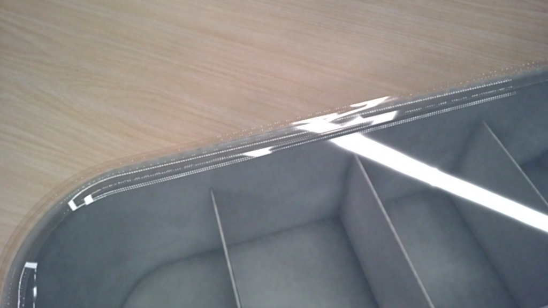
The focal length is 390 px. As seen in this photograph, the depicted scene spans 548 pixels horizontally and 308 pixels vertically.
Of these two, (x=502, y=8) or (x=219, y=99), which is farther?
(x=502, y=8)

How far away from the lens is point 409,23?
0.985 feet

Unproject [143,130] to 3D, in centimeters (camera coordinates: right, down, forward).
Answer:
(-8.1, -1.5, 24.3)

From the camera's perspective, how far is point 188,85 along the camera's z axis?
264 mm

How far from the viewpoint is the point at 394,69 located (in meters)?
0.27

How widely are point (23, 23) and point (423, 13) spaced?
30.9cm

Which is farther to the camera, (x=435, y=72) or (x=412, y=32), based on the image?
(x=412, y=32)

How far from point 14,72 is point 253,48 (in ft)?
0.55

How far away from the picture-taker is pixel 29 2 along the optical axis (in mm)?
315

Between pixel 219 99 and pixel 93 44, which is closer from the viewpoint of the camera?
pixel 219 99

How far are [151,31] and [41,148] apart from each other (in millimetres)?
117

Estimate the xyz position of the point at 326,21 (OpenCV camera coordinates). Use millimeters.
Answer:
(41, -102, 301)

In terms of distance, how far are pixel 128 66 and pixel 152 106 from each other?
4.4 centimetres

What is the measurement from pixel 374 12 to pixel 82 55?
0.22 metres

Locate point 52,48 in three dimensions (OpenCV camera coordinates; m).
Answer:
(-0.161, -0.077, 0.284)

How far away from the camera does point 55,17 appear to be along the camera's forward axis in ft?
1.00

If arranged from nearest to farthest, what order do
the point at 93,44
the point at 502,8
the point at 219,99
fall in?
the point at 219,99 < the point at 93,44 < the point at 502,8

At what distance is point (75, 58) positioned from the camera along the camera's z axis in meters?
0.28

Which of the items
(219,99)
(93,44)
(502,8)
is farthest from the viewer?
(502,8)

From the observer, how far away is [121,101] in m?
0.26

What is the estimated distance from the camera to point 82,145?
236 mm

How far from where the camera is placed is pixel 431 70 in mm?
272

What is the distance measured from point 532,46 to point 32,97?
1.152 ft
